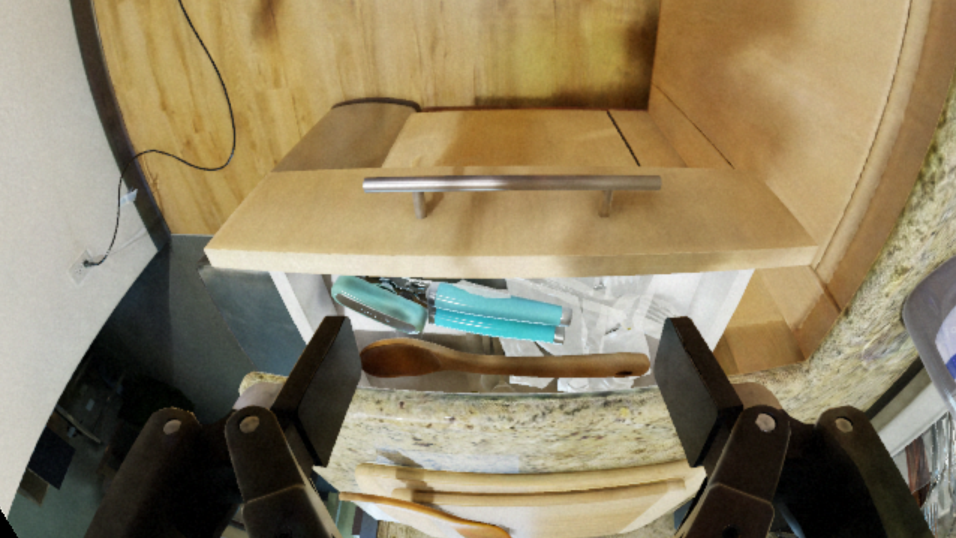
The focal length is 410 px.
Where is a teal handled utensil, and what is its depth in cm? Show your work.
Location: (465, 310)
Edges: (332, 295), (569, 326)
Size in pixels = √((569 - 332)² + (326 - 295)²) = 239 px
True size ≈ 20.8 cm
Distance from the camera = focal length × true size / size in pixels = 410 × 20.8 / 239 = 35.7 cm
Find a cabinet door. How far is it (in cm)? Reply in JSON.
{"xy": [809, 93], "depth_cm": 35.1}
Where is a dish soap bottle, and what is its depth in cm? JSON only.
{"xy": [944, 301], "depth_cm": 18.1}
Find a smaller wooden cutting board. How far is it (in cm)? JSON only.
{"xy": [642, 508], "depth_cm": 39.6}
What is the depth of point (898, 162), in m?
0.23
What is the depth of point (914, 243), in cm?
19.5
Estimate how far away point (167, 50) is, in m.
0.87
